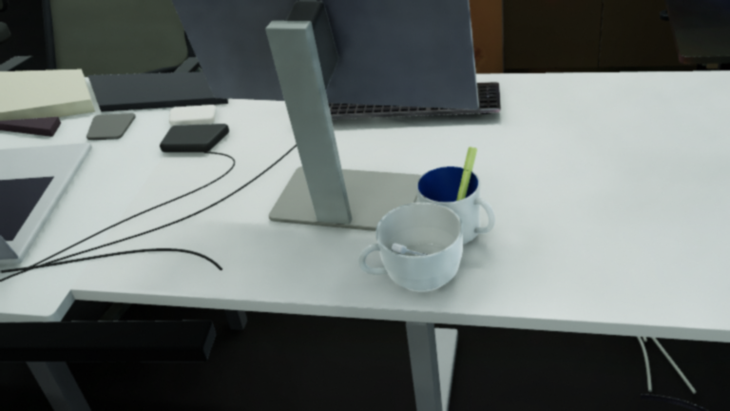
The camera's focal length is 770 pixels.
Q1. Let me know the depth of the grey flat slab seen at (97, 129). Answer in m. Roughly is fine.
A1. 1.7

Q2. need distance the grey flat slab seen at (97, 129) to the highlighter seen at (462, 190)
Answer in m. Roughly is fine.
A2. 0.9

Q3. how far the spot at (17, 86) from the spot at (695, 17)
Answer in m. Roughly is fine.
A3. 1.7

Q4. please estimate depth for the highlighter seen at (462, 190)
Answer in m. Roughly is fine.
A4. 1.3

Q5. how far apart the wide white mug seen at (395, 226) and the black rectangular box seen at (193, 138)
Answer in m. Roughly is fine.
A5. 0.6

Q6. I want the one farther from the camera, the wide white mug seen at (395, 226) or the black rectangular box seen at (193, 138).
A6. black rectangular box

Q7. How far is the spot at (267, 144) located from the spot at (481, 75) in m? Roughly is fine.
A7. 0.5

